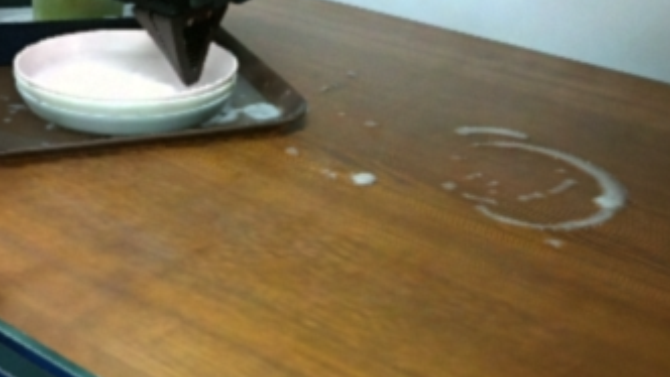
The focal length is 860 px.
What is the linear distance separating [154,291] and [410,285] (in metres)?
0.155

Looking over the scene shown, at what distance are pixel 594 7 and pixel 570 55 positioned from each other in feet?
0.193

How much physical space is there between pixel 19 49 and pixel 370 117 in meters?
0.333

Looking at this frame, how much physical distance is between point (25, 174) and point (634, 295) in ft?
1.398

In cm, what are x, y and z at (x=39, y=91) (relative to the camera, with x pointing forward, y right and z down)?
(66.5, -23.0, -7.5)

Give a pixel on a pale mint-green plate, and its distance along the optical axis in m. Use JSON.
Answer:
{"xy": [57, 99], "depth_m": 0.658}

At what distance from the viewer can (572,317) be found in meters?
0.510

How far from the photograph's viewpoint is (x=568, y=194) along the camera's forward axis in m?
0.665

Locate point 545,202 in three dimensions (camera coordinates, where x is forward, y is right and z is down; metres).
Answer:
(0.648, 0.157, 0.012)

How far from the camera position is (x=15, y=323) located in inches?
17.92

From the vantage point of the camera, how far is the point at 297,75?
0.861 m

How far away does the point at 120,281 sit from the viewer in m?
0.502

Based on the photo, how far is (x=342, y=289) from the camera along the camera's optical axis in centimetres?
51.5

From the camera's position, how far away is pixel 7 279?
49.3cm

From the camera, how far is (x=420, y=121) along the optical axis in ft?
2.545
